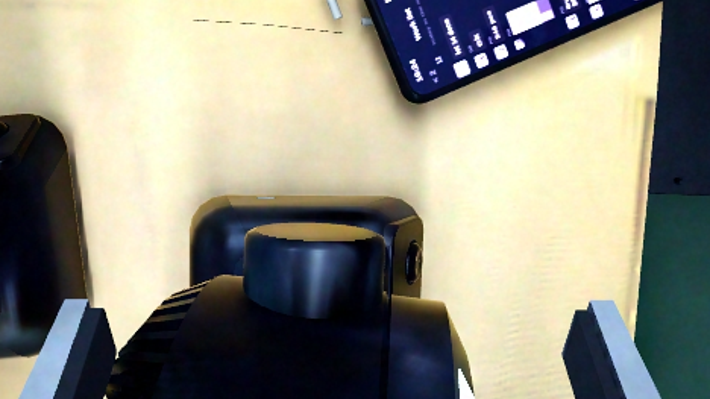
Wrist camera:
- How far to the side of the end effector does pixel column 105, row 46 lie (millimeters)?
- 120 millimeters to the left
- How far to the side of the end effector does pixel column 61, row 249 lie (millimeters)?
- 133 millimeters to the left
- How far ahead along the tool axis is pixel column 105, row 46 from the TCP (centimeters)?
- 26.3 centimeters
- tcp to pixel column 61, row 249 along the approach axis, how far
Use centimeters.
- 17.4 centimeters
